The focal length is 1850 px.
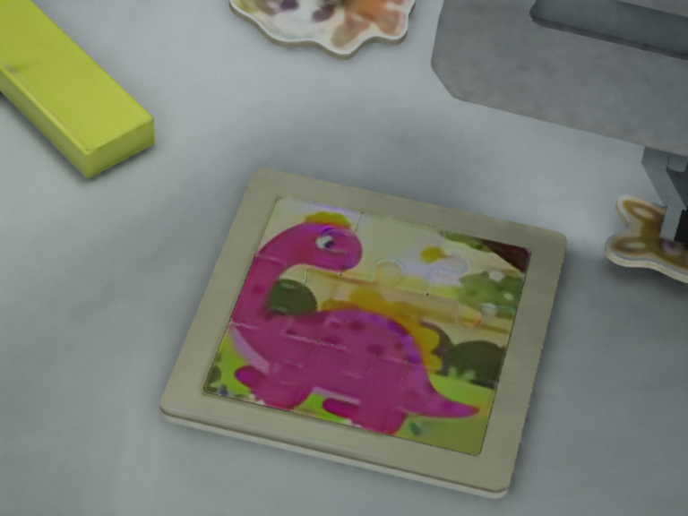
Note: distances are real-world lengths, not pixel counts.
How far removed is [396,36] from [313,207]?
3.70 inches

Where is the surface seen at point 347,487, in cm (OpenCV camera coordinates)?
(0.1, 7.0, 56.0)

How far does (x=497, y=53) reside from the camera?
55.2 centimetres

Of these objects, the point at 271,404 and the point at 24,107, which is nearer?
the point at 271,404

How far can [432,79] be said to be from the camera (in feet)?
2.23

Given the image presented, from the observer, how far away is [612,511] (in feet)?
1.83

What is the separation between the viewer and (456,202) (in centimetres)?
64.0

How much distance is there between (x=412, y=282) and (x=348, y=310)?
0.02m

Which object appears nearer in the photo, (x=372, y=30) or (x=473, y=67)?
(x=473, y=67)

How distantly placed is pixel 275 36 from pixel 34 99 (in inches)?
3.80

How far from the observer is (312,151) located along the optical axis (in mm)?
654

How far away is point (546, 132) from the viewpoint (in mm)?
665

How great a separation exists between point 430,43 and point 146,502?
0.23m

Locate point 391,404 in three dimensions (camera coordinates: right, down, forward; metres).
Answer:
(0.015, 0.046, 0.576)

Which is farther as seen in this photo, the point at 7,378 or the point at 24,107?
the point at 24,107

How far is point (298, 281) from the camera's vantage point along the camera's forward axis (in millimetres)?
608

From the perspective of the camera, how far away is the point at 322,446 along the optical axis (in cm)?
56.5
